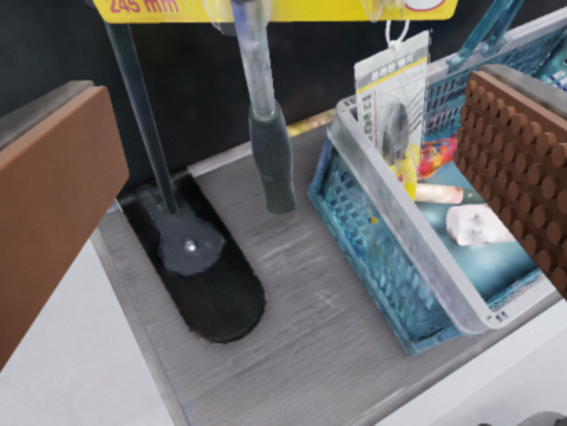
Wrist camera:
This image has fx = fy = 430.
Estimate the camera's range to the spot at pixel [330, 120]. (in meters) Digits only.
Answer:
0.513
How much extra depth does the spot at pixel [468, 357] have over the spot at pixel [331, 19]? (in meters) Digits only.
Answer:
0.249
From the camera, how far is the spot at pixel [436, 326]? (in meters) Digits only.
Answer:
0.349
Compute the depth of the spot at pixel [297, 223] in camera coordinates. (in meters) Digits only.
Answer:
0.456
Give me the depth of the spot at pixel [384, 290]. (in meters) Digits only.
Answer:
0.410
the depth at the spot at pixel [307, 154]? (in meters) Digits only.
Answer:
0.492
